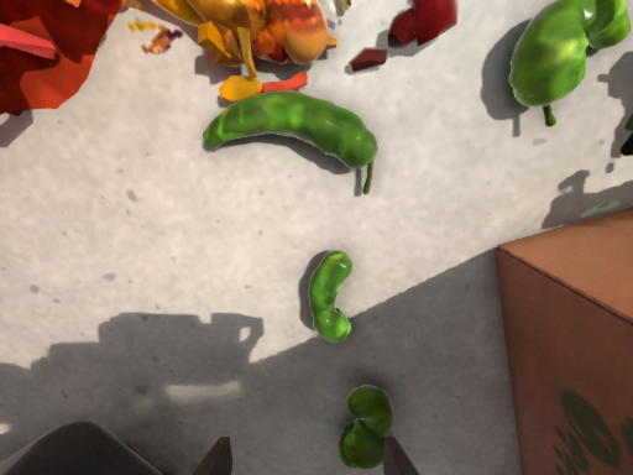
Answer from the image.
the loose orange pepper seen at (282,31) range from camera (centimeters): 13.0
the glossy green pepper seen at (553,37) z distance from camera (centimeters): 12.6
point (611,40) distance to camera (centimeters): 13.9
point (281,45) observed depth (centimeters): 13.7
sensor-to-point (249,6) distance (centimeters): 12.3
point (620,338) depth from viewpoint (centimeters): 11.0
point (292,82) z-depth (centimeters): 15.1
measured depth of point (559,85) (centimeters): 13.2
